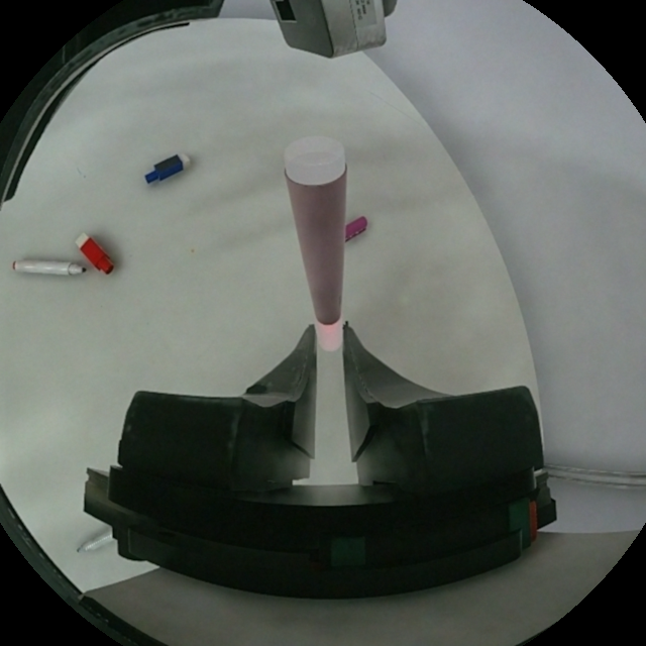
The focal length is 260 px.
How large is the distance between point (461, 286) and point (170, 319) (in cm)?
31.1

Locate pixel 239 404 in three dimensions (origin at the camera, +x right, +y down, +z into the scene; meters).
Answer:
(-0.012, 0.011, 0.034)

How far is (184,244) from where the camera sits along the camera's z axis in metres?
0.174

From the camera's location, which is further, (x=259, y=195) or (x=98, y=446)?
(x=259, y=195)

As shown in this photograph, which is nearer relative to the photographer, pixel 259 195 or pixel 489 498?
pixel 489 498

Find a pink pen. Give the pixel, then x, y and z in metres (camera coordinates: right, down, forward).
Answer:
(315, 232), at (-0.002, -0.019, 0.054)

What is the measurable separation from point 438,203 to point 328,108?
19.2 cm

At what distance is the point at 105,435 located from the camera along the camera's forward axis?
130 mm

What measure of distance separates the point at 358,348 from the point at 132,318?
0.158 metres

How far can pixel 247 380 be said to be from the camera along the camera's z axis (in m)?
0.180

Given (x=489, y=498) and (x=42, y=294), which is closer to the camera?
(x=489, y=498)

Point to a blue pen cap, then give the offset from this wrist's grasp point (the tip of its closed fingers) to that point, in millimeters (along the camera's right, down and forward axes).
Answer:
(174, 168), offset (-126, -126, 26)

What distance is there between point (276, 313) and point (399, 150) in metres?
0.282

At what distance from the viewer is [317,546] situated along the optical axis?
0.065ft

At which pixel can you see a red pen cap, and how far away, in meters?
[104, 263], 0.137 meters

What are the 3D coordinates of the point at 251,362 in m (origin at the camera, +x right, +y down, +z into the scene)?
(-0.051, 0.029, 0.183)

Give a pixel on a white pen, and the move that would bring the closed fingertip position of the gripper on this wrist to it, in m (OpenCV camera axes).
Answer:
[48,270], offset (-0.211, -0.038, -0.022)

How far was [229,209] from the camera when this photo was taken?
19.2cm

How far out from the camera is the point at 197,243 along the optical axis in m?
0.178

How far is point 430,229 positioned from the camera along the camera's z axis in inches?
11.17

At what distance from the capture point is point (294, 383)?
76mm
